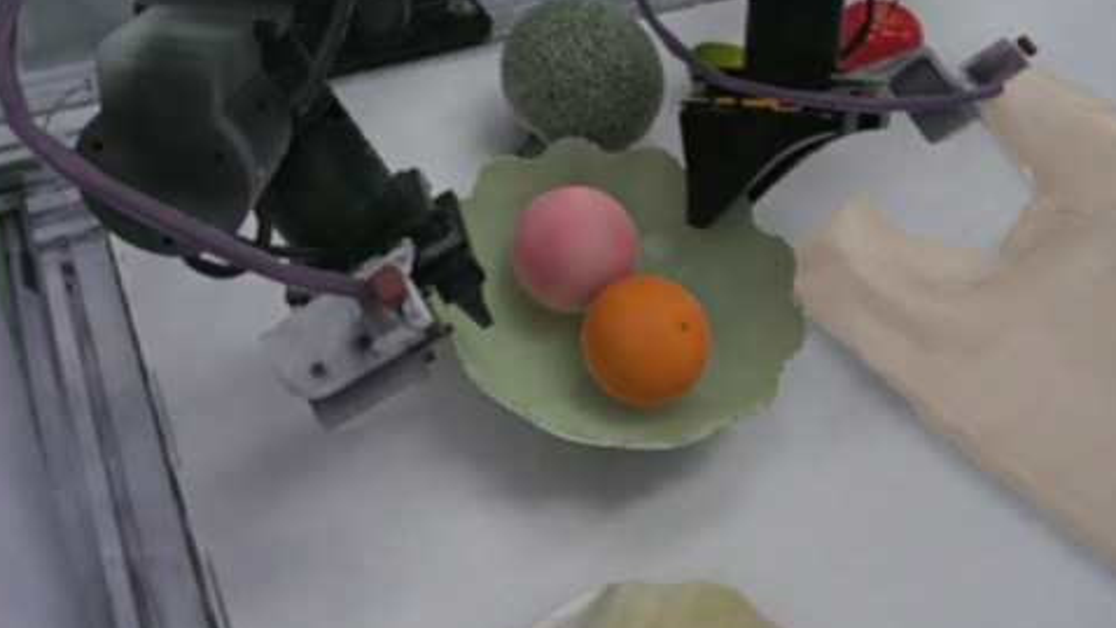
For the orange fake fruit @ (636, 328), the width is 75 mm.
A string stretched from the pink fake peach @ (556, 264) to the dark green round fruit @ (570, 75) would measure 141 mm.
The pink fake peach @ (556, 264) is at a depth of 515 mm.
